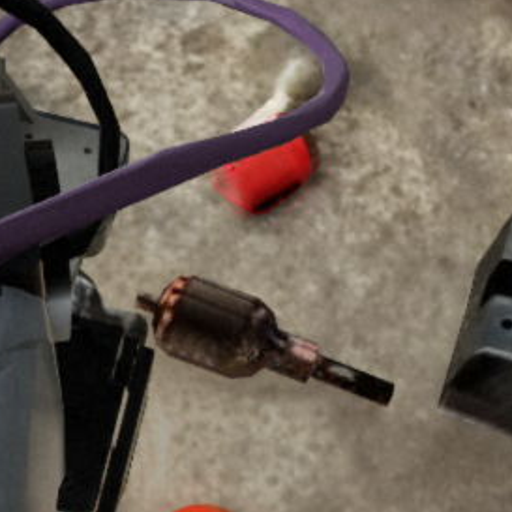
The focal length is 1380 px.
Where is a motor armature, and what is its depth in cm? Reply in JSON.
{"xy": [231, 332], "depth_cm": 54.4}
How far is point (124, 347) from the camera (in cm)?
45.6
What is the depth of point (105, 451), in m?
0.422
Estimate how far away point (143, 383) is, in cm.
46.6
